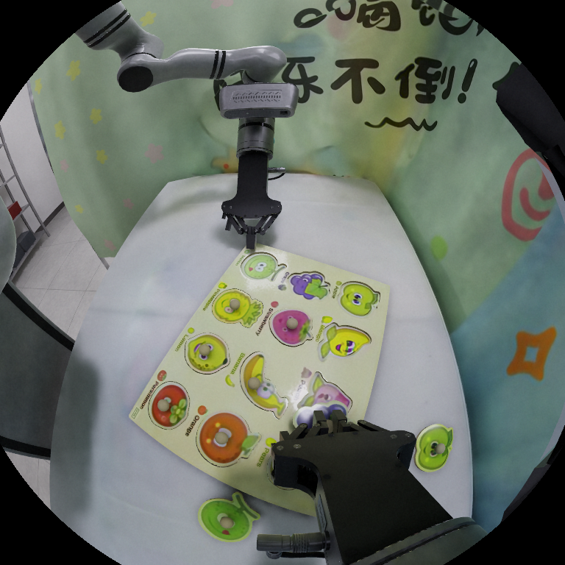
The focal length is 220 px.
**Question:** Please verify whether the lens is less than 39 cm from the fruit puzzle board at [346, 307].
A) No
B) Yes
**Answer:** B

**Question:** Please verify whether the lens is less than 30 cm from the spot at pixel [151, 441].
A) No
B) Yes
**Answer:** B

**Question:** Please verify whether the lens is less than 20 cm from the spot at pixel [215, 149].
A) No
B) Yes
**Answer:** A

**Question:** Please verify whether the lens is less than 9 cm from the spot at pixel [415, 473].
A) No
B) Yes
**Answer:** A

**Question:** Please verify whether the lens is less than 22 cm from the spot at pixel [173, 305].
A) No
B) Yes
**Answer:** A

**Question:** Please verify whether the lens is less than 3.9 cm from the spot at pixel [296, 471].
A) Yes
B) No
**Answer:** B

